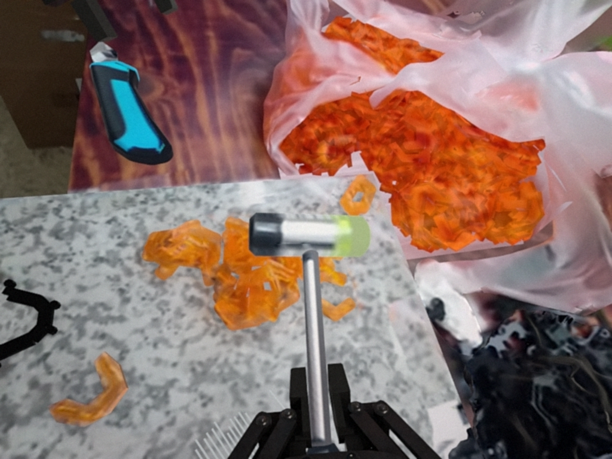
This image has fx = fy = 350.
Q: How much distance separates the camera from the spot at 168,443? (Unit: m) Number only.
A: 0.207
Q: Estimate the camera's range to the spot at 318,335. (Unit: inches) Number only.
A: 7.0
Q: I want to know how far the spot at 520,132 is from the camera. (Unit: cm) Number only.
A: 27.5
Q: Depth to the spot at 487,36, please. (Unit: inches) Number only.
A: 14.0
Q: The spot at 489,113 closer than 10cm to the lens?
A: No
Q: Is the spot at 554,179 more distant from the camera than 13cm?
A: Yes
